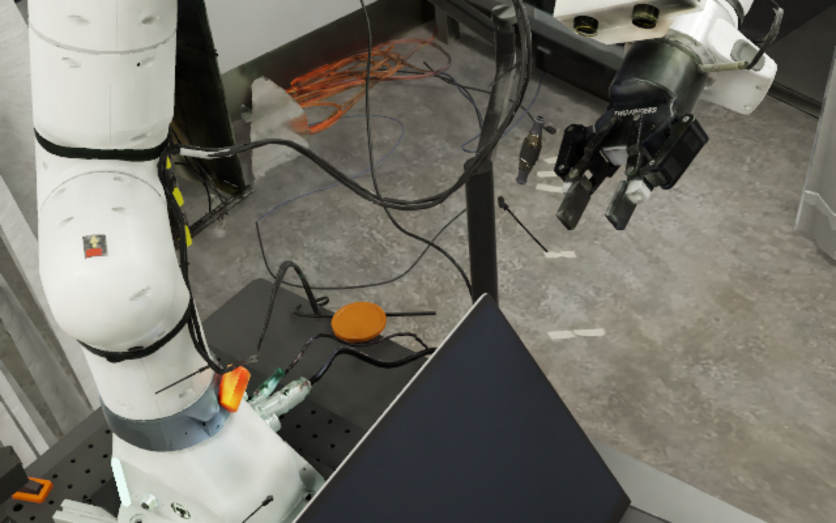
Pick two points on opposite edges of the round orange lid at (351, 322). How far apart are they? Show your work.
Real size: about 6.8 cm
Endpoints: (331, 322), (386, 322)
Size in pixels = 386 - 331 = 55 px
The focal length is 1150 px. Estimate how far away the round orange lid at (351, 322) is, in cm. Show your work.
Depth = focal length * real size / size in pixels = 1150 * 6.8 / 55 = 142.2 cm
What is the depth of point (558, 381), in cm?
247.4
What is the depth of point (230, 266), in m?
2.847
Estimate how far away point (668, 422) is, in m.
2.364
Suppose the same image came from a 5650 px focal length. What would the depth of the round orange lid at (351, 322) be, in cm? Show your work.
Depth = focal length * real size / size in pixels = 5650 * 6.8 / 55 = 698.5 cm
